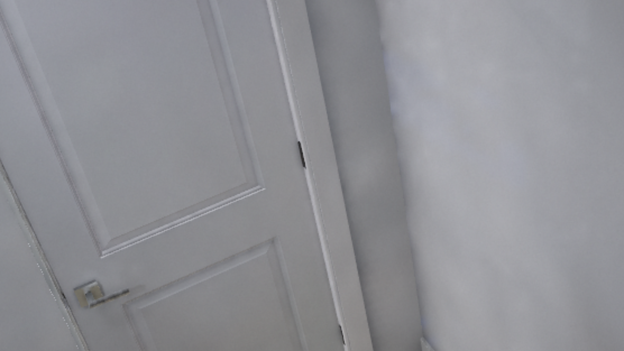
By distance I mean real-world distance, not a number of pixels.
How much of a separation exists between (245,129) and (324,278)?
2.109 feet

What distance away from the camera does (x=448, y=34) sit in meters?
2.047

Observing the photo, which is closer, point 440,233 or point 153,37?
point 153,37

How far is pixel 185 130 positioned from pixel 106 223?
13.16 inches

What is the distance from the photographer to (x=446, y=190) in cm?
242.4

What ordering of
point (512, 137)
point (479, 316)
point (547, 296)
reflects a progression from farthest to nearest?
point (479, 316)
point (547, 296)
point (512, 137)

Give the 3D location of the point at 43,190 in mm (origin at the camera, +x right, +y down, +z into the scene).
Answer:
(-683, 37, 2252)

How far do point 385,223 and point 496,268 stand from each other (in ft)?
1.782

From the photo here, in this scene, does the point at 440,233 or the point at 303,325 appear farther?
the point at 303,325

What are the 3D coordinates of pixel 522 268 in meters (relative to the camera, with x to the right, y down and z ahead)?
(0.513, 0.227, 2.172)

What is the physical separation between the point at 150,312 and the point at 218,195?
1.361 feet

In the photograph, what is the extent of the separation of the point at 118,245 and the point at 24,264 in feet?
0.846

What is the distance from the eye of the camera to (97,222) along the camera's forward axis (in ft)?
7.802

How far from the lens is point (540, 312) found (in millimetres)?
2175

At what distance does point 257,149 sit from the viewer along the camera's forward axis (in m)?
2.469

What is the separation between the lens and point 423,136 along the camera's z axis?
2422mm

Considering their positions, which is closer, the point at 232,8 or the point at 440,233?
the point at 232,8

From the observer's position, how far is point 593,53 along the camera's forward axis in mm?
1562

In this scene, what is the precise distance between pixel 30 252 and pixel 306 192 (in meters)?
0.797

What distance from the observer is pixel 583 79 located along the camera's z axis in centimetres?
162.1

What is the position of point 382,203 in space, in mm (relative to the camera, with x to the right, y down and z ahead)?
(216, 86, 2741)

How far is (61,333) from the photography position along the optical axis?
2.472m

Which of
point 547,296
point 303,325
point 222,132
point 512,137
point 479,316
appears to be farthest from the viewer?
point 303,325
